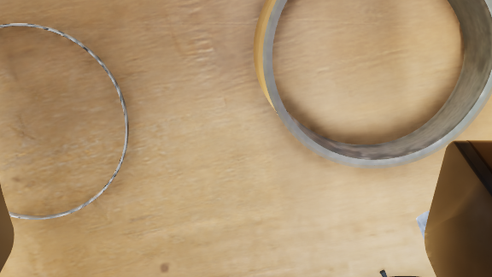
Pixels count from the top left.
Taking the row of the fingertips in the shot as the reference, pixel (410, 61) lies above it.
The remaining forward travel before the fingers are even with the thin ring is 0.113 m.
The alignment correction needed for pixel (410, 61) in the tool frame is 0.072 m right and 0.031 m down.
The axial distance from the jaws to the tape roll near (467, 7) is 0.105 m.
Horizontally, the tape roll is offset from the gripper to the right.
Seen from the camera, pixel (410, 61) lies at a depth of 0.197 m.
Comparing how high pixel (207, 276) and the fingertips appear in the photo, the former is lower.
